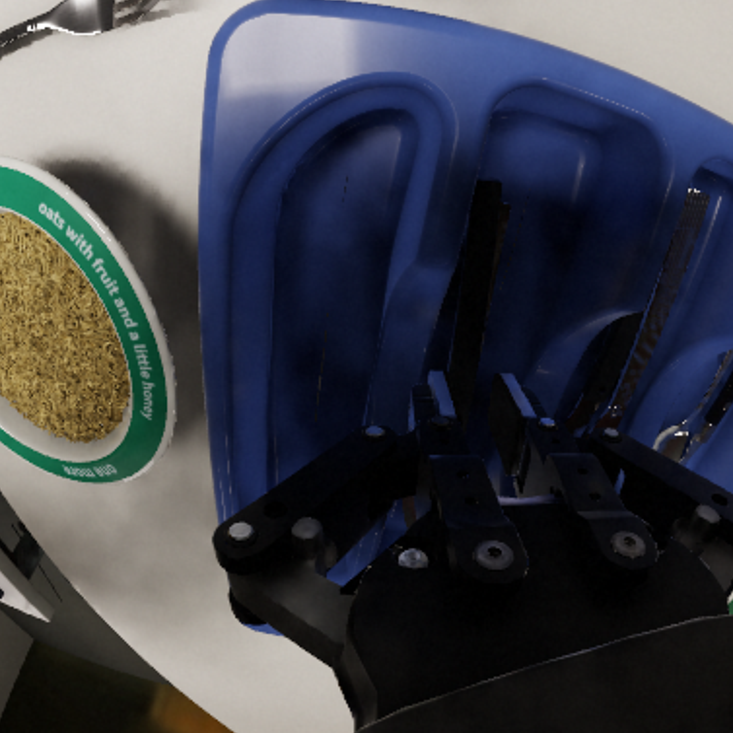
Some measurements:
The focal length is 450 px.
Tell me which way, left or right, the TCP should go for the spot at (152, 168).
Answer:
Left, that's it.
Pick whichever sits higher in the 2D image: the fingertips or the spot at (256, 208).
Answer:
In the 2D image, the spot at (256, 208) appears higher than the fingertips.
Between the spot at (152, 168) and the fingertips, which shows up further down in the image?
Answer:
In the image, the fingertips appear further down.
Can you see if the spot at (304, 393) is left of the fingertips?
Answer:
yes
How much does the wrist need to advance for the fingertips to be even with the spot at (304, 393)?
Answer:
The spot at (304, 393): 36 millimeters.
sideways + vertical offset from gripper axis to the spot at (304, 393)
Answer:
Go 70 millimeters left and 18 millimeters down.
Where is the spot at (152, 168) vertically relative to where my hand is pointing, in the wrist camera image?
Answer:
Move 90 millimeters up.
